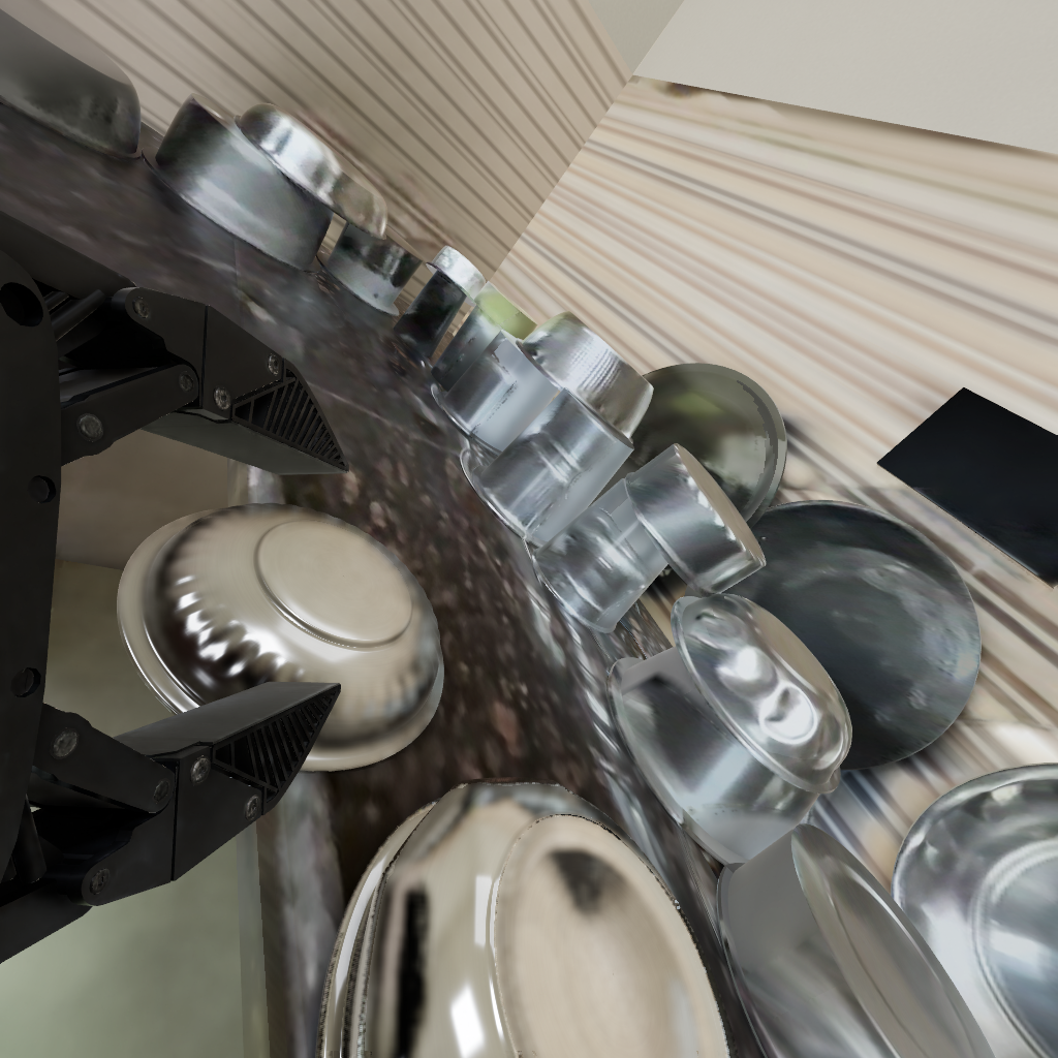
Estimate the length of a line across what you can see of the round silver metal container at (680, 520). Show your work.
True span ≈ 13.5 cm
Opposite edges: (650, 459), (734, 584)
Apparent span = sqrt((734 - 650)^2 + (584 - 459)^2) = 151 px
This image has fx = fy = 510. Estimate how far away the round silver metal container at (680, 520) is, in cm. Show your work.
Depth = focal length * true span / apparent span = 510 * 13.5 / 151 = 45.6 cm
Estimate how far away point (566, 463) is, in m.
0.550
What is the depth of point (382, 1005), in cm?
15.1
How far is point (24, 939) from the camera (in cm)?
8.1
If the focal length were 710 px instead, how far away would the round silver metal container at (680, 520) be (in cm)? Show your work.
Depth = focal length * true span / apparent span = 710 * 13.5 / 151 = 63.5 cm
